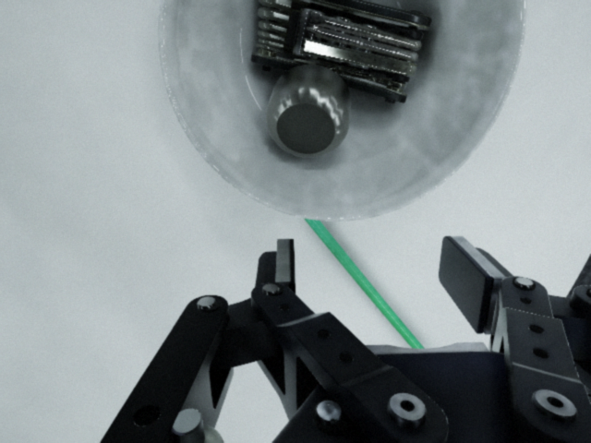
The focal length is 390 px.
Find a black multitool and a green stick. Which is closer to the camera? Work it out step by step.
Black multitool: at (345, 40), depth: about 19.0 cm
Green stick: at (327, 236), depth: about 27.1 cm
Comparison: 19.0 < 27.1
Closer to the camera: black multitool
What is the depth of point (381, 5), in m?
0.191
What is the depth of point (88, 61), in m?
0.233
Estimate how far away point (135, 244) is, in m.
0.278
